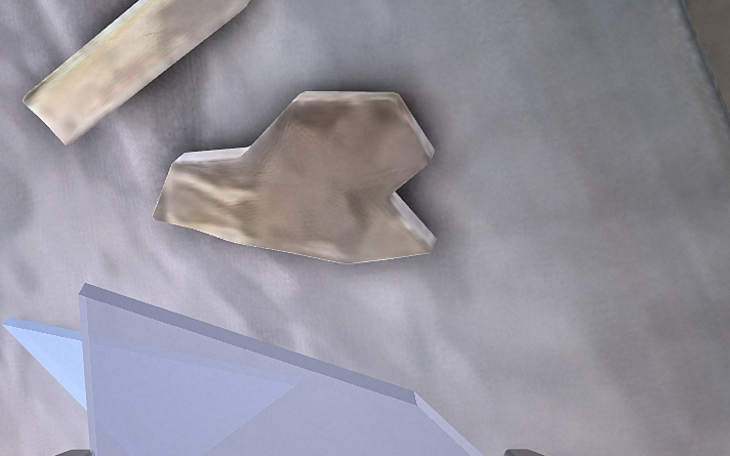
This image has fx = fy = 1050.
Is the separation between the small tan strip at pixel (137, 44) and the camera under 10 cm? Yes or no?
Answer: No
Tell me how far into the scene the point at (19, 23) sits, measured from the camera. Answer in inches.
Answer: 8.8 in
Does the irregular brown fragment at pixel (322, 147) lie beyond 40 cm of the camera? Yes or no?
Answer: No
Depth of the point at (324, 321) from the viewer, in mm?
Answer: 231 mm
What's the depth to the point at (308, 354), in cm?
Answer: 23.6 cm
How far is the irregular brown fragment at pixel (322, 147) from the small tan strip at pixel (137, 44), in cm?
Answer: 4.2 cm
